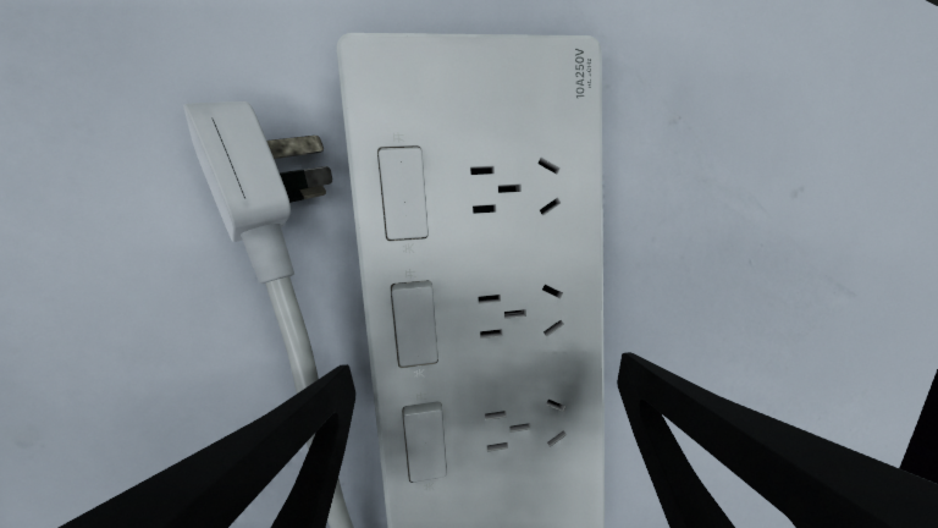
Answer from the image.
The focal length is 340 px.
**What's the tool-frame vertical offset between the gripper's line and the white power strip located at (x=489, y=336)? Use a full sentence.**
To bring the jaws onto the white power strip located at (x=489, y=336) vertically in the wrist view, the gripper should travel 6 mm up.

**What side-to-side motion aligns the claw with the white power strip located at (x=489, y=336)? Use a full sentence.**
Compared with the fingertips, the white power strip located at (x=489, y=336) sits off to the side by 2 mm right.

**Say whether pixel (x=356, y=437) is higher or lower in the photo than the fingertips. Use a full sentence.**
In the photo, pixel (x=356, y=437) appears lower than the fingertips.

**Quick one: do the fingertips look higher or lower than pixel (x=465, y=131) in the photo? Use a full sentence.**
In the photo, the fingertips appear lower than pixel (x=465, y=131).

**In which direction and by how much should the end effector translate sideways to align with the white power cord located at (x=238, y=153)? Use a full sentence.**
I need to move sideways to line up with the white power cord located at (x=238, y=153), and the move is 70 mm left.

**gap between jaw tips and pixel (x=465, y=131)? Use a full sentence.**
From the end effector fingertips to pixel (x=465, y=131) it is 80 mm.

